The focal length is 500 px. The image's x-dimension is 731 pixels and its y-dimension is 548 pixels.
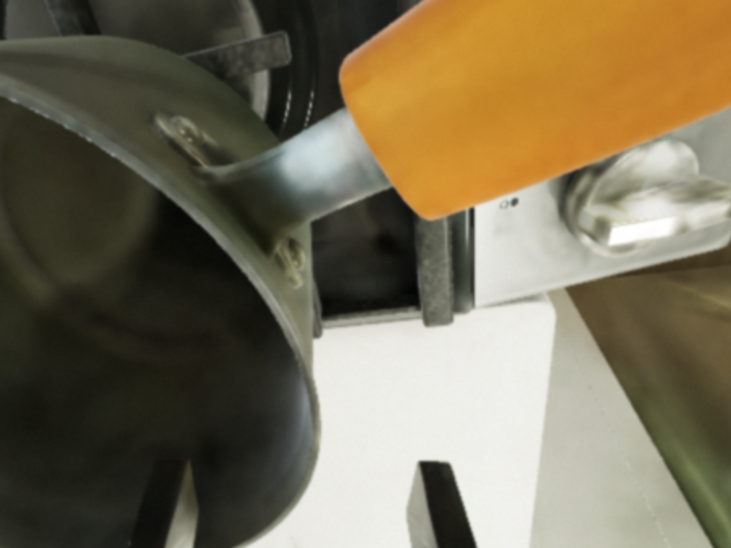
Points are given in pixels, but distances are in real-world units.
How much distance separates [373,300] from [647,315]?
98.7cm

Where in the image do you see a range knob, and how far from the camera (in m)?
[618,208], 0.222 m

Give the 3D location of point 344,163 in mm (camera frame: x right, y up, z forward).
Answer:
(-4, 18, 86)

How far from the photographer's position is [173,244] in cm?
21.9

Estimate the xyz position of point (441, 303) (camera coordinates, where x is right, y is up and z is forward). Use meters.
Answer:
(0.033, -0.016, 0.239)

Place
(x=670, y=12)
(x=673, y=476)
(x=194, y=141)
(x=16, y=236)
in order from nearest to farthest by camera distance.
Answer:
(x=670, y=12) < (x=194, y=141) < (x=16, y=236) < (x=673, y=476)

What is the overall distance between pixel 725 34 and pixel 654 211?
177 millimetres

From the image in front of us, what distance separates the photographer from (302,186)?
0.306 ft

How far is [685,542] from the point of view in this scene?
66.1 centimetres

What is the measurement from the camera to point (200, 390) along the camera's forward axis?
0.222 metres

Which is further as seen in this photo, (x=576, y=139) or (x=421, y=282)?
(x=421, y=282)

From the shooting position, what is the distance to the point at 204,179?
102 millimetres

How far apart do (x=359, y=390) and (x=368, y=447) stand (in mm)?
55

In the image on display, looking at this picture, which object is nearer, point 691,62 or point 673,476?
point 691,62

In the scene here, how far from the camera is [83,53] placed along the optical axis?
12.5 cm

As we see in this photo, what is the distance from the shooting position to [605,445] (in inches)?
31.73

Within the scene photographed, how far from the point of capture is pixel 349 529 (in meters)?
0.390

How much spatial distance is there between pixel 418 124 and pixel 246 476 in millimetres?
143
